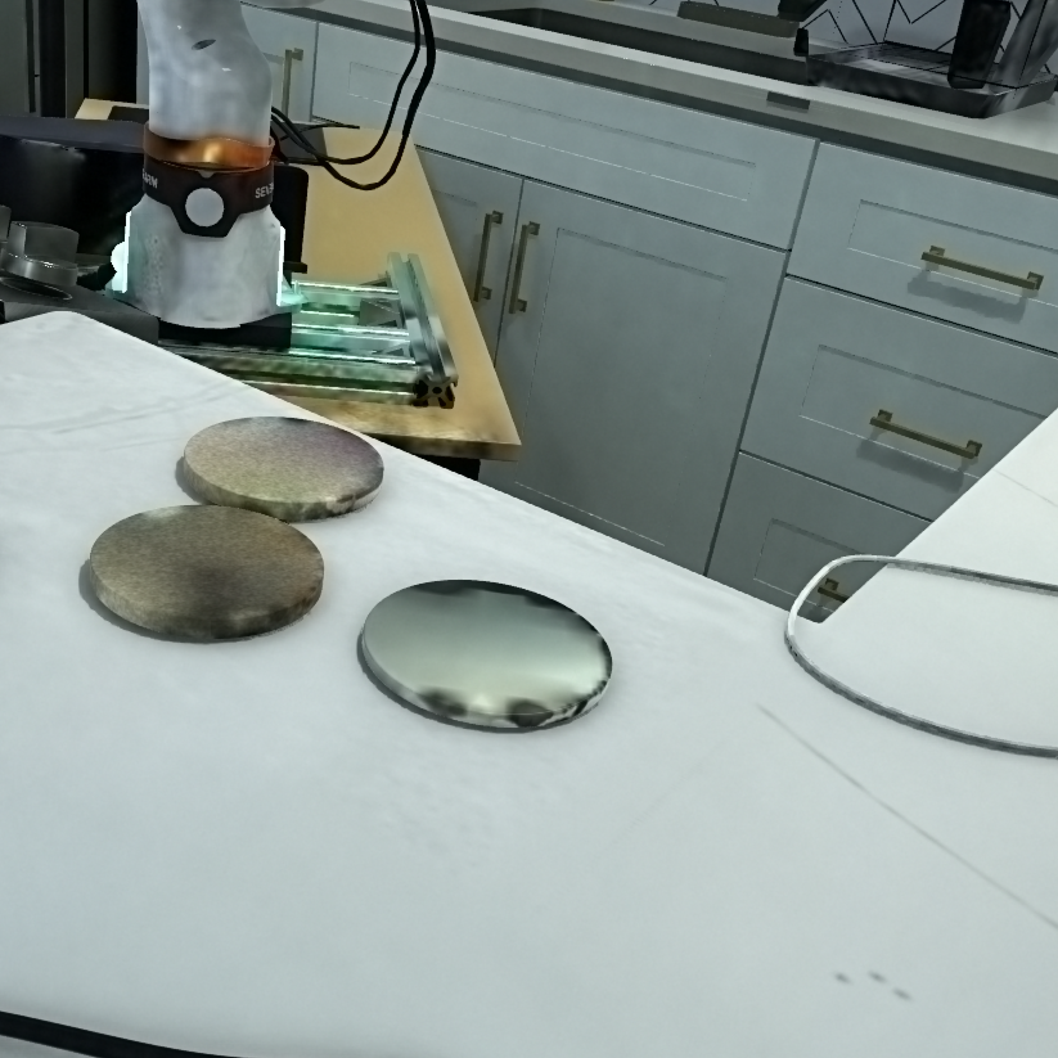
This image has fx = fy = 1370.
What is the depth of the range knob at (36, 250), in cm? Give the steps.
True size ≈ 4.8 cm
Opposite edges: (6, 245), (75, 258)
Size in the image = √((75 - 6)² + (258 - 245)²) = 70 px
Depth = focal length × true size / size in the image = 1370 × 4.8 / 70 = 93.9 cm
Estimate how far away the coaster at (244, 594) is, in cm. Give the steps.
True size ≈ 9.7 cm
Opposite edges: (89, 572), (323, 572)
Size in the image = 323 - 89 = 234 px
Depth = focal length × true size / size in the image = 1370 × 9.7 / 234 = 56.8 cm
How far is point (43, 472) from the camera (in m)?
0.660
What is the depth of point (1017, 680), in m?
0.583
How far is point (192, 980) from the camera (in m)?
0.393
